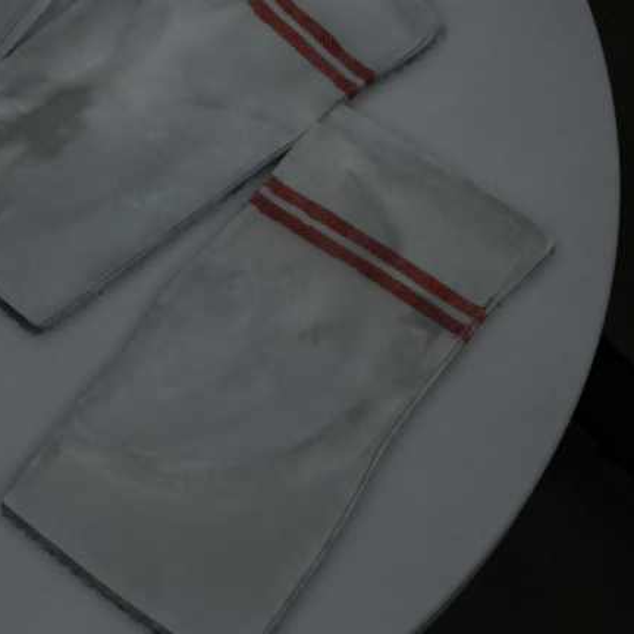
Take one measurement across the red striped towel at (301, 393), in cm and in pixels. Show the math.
Physical size ≈ 14.7 cm
Endpoints: (163, 292), (384, 454)
Size in the image = √((384 - 163)² + (454 - 292)²) = 274 px
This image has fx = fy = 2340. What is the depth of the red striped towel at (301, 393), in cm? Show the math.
Distance = focal length × physical size / size in the image = 2340 × 14.7 / 274 = 125.5 cm
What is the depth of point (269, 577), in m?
1.183
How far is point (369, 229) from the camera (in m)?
1.295
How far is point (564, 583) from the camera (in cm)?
198.1
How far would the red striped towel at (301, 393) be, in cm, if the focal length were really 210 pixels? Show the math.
Distance = focal length × physical size / size in the image = 210 × 14.7 / 274 = 11.3 cm
